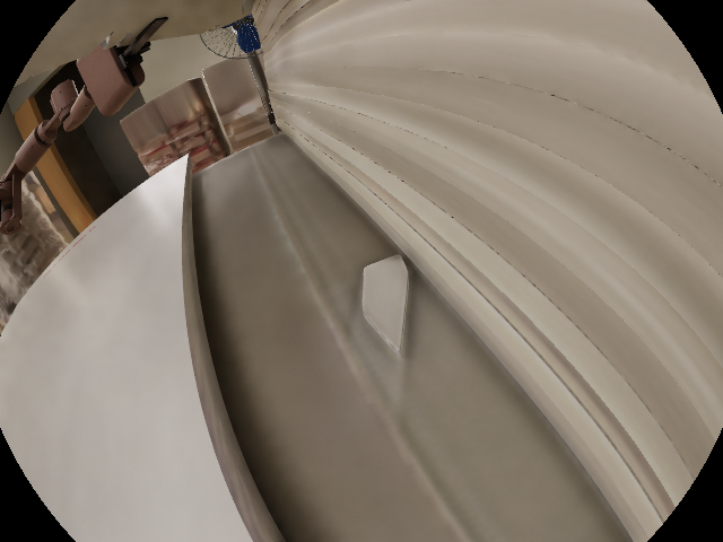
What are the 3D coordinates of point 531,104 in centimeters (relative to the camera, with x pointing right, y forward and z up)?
(2.3, 2.7, 2.3)

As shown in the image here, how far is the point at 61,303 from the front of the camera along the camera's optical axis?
0.355 feet

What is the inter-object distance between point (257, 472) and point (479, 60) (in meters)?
0.099

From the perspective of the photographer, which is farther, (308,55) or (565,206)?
(308,55)

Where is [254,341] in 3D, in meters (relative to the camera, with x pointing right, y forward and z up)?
(-0.035, 0.082, -0.023)

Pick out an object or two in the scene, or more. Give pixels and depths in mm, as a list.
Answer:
- stand fan (242, 26): 876 mm
- small cardboard scrap (390, 317): 74 mm

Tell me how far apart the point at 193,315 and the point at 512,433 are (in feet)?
0.337

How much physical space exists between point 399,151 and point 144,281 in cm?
11.7

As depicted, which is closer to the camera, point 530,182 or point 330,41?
point 530,182

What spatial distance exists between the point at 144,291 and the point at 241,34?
1.536 meters

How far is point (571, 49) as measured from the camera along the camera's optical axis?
0.017 m

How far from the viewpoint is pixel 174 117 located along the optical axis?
3.316 feet

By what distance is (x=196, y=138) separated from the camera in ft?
3.746

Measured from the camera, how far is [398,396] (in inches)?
2.46

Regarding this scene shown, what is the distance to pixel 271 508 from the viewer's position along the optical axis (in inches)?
1.80

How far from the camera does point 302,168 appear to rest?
168mm

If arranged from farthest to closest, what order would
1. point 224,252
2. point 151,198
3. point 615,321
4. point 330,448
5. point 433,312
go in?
1. point 151,198
2. point 224,252
3. point 433,312
4. point 330,448
5. point 615,321

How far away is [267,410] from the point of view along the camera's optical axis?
65 millimetres
